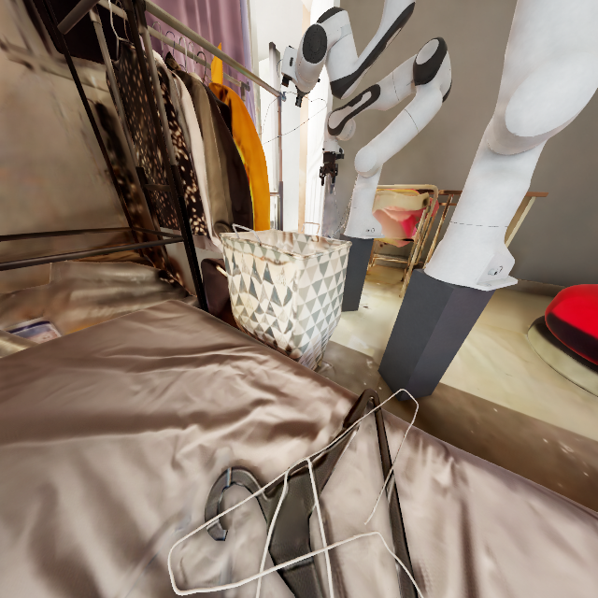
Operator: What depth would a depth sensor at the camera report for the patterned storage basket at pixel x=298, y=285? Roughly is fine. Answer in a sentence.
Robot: In this image, the depth of the patterned storage basket at pixel x=298, y=285 is roughly 17 inches.
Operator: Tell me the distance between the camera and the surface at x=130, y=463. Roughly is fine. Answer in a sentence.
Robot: The surface at x=130, y=463 has a depth from the camera of 10 inches.
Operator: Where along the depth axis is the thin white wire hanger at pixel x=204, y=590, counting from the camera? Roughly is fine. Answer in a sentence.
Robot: The depth at the thin white wire hanger at pixel x=204, y=590 is 7 inches.
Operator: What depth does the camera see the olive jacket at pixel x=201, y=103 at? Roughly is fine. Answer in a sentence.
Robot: From where the picture was taken, the olive jacket at pixel x=201, y=103 is about 26 inches away.
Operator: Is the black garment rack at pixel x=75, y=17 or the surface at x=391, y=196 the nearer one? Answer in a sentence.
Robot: Out of the black garment rack at pixel x=75, y=17 and the surface at x=391, y=196, closest to the camera is the black garment rack at pixel x=75, y=17.
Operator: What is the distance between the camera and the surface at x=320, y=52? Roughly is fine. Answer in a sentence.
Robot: Seen from the camera, the surface at x=320, y=52 lies at a depth of 21 inches.
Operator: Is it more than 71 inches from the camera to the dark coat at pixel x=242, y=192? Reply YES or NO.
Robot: NO
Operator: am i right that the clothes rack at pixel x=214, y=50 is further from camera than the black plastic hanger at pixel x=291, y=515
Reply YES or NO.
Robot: YES
